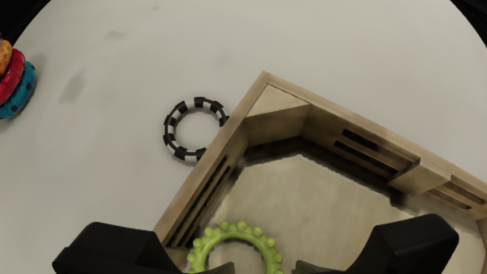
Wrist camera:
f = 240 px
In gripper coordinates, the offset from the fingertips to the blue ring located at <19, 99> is 32.1 centimetres to the left, 9.9 centimetres up and 9.6 centimetres forward.
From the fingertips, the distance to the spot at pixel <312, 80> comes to 17.1 centimetres.
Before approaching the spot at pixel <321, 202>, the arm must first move 4.4 centimetres to the right and 2.1 centimetres up.
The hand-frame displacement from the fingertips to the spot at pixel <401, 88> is 15.1 centimetres to the right, 9.8 centimetres up and 12.2 centimetres forward.
